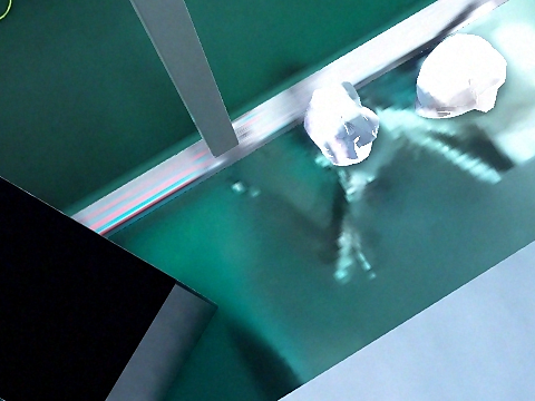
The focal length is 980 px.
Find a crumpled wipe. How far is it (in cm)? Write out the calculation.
Location: (347, 121)
Edge pixels: (314, 90), (367, 156)
Size in pixels = sqrt((367 - 314)**2 + (156 - 90)**2) = 85 px
Physical size ~ 11.2 cm
Distance from the camera = focal length * physical size / size in pixels = 980 * 11.2 / 85 = 129.1 cm
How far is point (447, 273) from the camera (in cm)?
127.0
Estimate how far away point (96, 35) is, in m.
1.331
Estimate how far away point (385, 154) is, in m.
1.296
